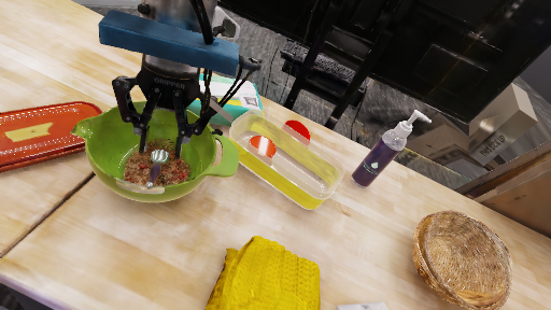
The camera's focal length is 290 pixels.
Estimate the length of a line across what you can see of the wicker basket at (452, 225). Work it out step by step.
True span ≈ 17.8 cm
Edges: (423, 241), (512, 285)
Apparent span = sqrt((512 - 423)^2 + (285 - 241)^2) = 99 px
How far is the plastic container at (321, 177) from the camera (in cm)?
61.9
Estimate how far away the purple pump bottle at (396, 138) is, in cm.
62.2
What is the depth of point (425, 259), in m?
0.509
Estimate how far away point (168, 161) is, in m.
0.527
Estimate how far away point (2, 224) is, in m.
0.391
